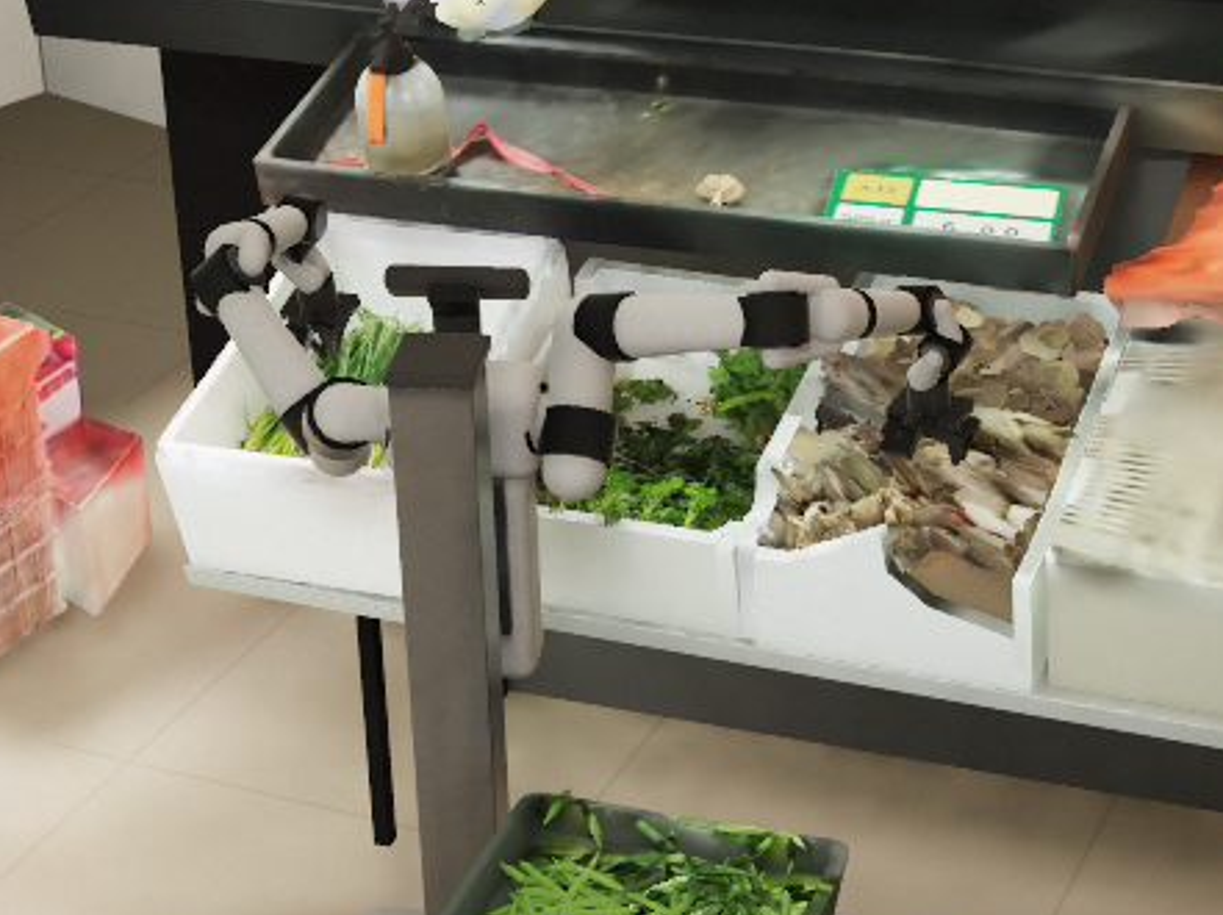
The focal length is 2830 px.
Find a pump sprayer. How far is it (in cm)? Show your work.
Pixel: (397, 112)
Edge pixels: (355, 98), (440, 84)
Size in the image = √((440 − 355)² + (98 − 84)²) = 86 px
True size ≈ 12.6 cm
Depth = focal length × true size ÷ size in the image = 2830 × 12.6 ÷ 86 = 414.6 cm
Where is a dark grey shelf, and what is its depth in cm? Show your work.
Pixel: (899, 126)
Edge pixels: (288, 114), (1111, 201)
Size in the image = √((1111 − 288)² + (201 − 114)²) = 828 px
True size ≈ 126.9 cm
Depth = focal length × true size ÷ size in the image = 2830 × 126.9 ÷ 828 = 433.7 cm
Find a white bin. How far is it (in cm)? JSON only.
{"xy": [586, 569], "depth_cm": 387.7}
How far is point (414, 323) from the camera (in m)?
4.405
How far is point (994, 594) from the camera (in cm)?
365.9
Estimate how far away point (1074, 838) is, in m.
4.599
